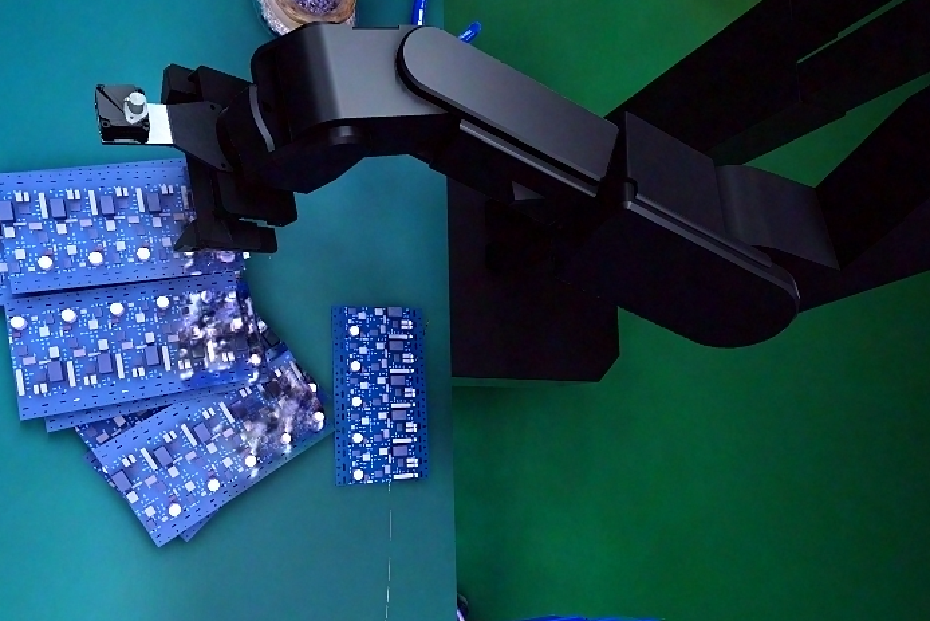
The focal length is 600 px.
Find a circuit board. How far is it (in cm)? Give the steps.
Pixel: (101, 221)
Opposite edges: (113, 169), (125, 282)
Apparent size = √((125 - 113)² + (282 - 169)²) = 114 px
Physical size ≈ 10.4 cm
Depth = focal length × physical size / apparent size = 600 × 10.4 / 114 = 54.7 cm
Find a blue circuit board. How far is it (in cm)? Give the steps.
Pixel: (386, 388)
Opposite edges: (377, 307), (382, 482)
Apparent size = √((382 - 377)² + (482 - 307)²) = 175 px
Physical size ≈ 18.8 cm
Depth = focal length × physical size / apparent size = 600 × 18.8 / 175 = 64.5 cm
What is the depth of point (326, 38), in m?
0.349
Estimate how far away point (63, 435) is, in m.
0.533
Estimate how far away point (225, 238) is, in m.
0.412
